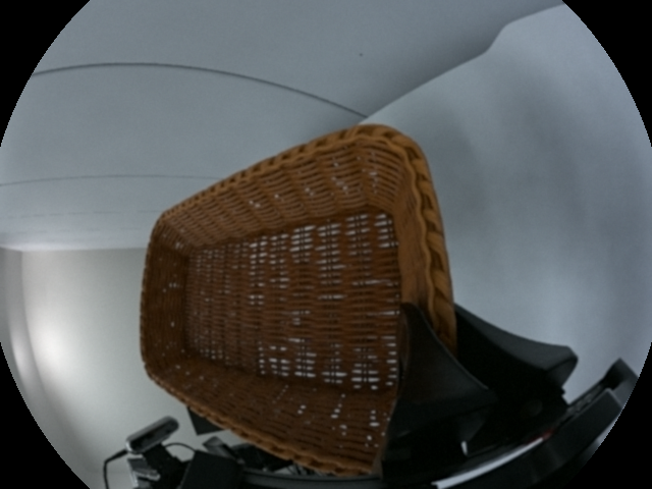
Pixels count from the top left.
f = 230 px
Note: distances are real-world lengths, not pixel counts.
Pixel [187, 153] and pixel [357, 18] sit about 42.5 centimetres from each other.
In the depth comparison of pixel [550, 199] and pixel [143, 309], the closer one is pixel [550, 199].
Relative to pixel [228, 9], pixel [357, 18] is further back by 3.4 centimetres.
In this image, the depth of pixel [427, 183] is roughly 9.5 centimetres.
In the real scene, pixel [427, 183] and the brown wicker basket at [394, 169] are separated by 3.7 centimetres, point to point.
Depth comparison of the brown wicker basket at [394, 169] and pixel [187, 153]: the farther is pixel [187, 153].
Between pixel [339, 367] and pixel [550, 199], the distance is 23.4 centimetres.
